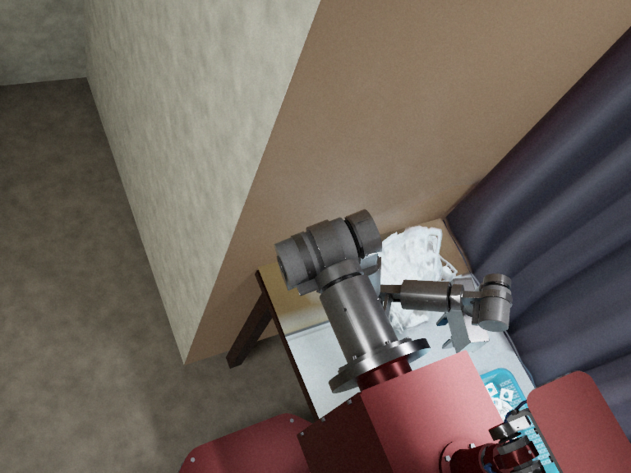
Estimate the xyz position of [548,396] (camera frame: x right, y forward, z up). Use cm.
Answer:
(23.4, 57.7, -16.0)

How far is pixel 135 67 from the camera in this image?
1.670 metres

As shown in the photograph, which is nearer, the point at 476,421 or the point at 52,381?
the point at 476,421

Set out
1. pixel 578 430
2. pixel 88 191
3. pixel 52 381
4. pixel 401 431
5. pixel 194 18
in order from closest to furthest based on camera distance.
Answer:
pixel 578 430 < pixel 401 431 < pixel 194 18 < pixel 52 381 < pixel 88 191

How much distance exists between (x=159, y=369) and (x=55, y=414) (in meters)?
0.351

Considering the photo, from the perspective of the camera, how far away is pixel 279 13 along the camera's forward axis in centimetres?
81.9

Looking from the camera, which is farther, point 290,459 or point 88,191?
point 88,191

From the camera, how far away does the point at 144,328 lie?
2064 mm

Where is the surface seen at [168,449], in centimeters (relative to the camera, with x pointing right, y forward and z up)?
(-48.7, 189.8, -70.4)

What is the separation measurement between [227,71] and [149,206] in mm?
1014

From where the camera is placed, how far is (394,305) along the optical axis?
4.792 ft

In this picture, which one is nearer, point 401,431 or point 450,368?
point 401,431

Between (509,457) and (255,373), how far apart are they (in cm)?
159.6

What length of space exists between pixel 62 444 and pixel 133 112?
107.6 centimetres

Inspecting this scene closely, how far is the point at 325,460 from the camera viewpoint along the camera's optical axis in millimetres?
856

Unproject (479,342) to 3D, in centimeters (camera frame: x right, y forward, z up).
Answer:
(33.7, 118.1, -21.7)

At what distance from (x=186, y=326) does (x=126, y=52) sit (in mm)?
867

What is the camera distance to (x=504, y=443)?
0.623 meters

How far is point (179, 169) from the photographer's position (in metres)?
1.493

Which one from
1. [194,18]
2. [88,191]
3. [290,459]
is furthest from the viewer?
[88,191]

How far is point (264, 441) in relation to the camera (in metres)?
1.701

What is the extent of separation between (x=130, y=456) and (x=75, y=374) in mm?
329

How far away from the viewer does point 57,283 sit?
204.8 centimetres
